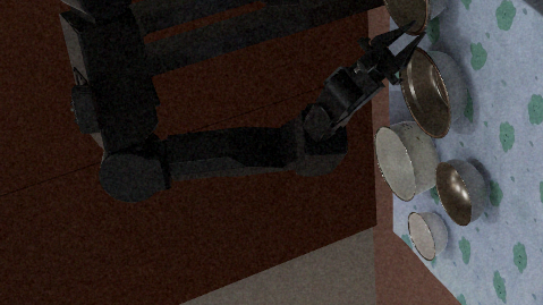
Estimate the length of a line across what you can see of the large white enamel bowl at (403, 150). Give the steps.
Physical span ≈ 14.7 cm
Opposite edges: (391, 126), (423, 191)
Apparent span = sqrt((423 - 391)^2 + (191 - 126)^2) = 72 px
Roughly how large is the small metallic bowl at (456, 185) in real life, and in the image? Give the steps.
Physical span ≈ 12.3 cm
Opposite edges: (452, 159), (472, 222)
Apparent span = sqrt((472 - 452)^2 + (222 - 159)^2) = 66 px
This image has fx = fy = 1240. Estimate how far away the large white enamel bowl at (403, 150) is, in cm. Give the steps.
Depth = focal length * physical span / apparent span = 1240 * 14.7 / 72 = 253.2 cm
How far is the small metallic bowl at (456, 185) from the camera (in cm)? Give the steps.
Depth = focal length * physical span / apparent span = 1240 * 12.3 / 66 = 231.1 cm
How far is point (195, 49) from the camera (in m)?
2.559
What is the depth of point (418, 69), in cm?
236.3
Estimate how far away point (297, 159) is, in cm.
245.9
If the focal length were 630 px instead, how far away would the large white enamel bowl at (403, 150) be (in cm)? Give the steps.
Depth = focal length * physical span / apparent span = 630 * 14.7 / 72 = 128.6 cm
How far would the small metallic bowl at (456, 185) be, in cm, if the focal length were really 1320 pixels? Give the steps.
Depth = focal length * physical span / apparent span = 1320 * 12.3 / 66 = 246.0 cm
